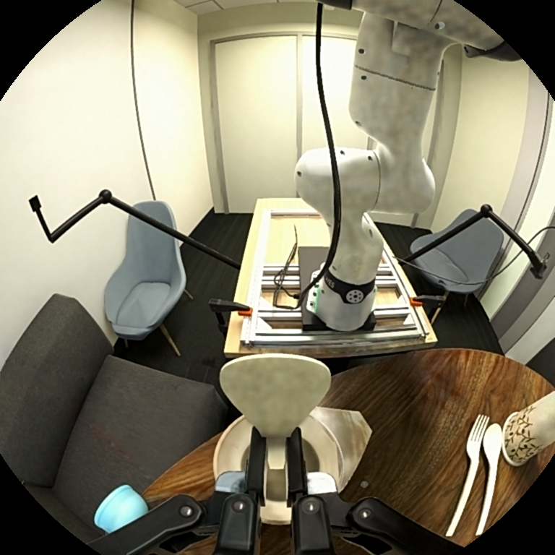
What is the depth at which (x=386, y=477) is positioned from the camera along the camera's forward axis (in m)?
0.14

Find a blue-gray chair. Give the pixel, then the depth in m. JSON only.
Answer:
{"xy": [136, 283], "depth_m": 1.410}

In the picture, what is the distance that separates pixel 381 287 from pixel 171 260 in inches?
49.13

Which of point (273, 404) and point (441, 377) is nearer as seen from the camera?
point (273, 404)

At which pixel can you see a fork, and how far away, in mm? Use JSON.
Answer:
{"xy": [470, 444], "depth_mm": 143}

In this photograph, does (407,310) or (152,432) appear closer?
(407,310)

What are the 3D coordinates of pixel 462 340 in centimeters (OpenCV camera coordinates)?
(146.2, 50.1, 132.6)

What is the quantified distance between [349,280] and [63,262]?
52.92 inches

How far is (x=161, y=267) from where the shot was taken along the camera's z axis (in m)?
1.42

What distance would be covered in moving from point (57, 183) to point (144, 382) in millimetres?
1101

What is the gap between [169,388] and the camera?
2.741ft

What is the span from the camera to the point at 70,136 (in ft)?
2.21

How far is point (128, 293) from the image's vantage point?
1330 millimetres

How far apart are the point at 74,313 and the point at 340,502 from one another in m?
1.18

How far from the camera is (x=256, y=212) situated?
1.14 m

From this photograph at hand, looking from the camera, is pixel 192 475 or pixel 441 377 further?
pixel 441 377

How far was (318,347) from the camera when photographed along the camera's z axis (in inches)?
21.60

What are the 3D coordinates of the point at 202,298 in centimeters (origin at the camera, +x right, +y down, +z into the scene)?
(-60.2, 16.6, 175.1)

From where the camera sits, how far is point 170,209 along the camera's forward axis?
128.5 cm
